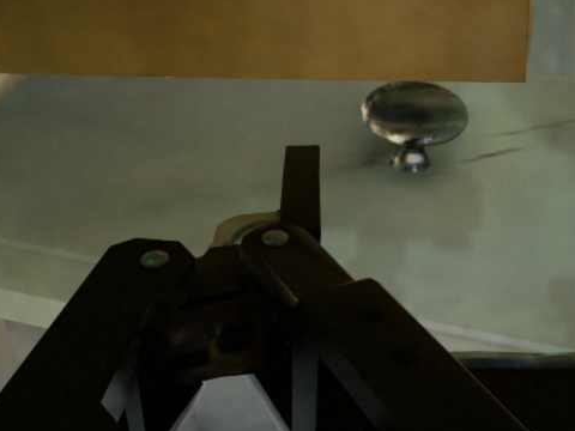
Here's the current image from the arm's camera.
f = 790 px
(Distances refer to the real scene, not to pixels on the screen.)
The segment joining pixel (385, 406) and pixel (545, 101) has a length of 7.9 in.
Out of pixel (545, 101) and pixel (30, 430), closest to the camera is pixel (30, 430).
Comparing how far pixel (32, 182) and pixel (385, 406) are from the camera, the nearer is pixel (385, 406).
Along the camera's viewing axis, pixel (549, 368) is 4.0 in out.
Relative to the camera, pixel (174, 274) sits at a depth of 4.5 in.
